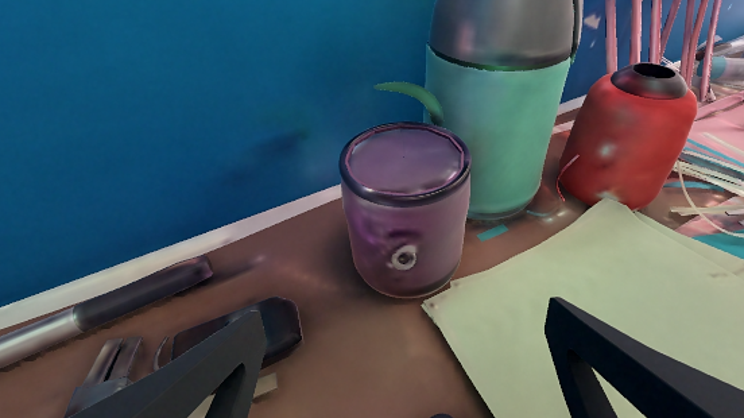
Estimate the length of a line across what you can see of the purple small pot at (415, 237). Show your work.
Real size ~ 6.4 cm
Opposite edges: (350, 238), (463, 235)
Size in pixels = sqrt((463 - 350)**2 + (238 - 235)**2) = 113 px
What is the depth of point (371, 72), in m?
0.255
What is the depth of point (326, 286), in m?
0.224
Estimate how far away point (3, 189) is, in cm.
18.6
